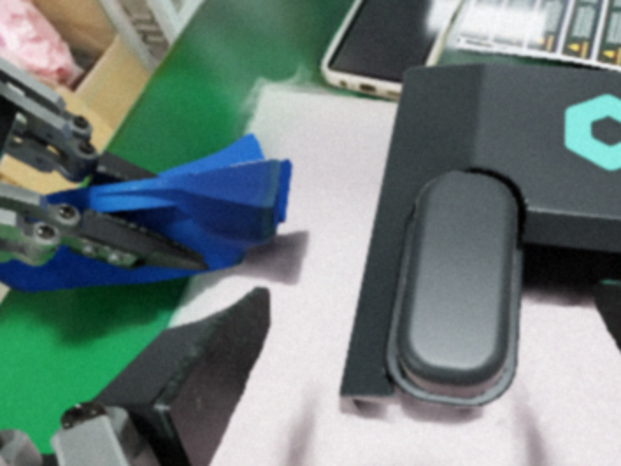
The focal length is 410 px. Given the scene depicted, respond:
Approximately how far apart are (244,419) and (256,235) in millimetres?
94

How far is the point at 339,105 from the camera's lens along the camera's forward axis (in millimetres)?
337

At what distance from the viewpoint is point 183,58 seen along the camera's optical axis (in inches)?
16.59

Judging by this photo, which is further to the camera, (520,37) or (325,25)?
(325,25)

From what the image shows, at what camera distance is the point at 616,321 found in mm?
89

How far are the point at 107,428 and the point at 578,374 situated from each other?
0.208m

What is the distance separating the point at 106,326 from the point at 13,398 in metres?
0.062

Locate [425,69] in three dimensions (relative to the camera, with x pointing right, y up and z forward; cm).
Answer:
(7.0, 8.4, 24.4)

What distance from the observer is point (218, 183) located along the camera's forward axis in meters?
0.217

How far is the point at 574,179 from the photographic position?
16.3 centimetres

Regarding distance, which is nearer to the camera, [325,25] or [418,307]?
[418,307]

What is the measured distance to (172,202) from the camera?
0.727ft

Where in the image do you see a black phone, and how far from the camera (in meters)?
[385, 25], 0.376 meters

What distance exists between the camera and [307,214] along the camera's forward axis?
276mm

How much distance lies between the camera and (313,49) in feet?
1.299

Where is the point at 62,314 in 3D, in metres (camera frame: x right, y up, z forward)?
(-0.146, -0.061, 0.294)

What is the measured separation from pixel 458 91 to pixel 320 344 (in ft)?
0.487
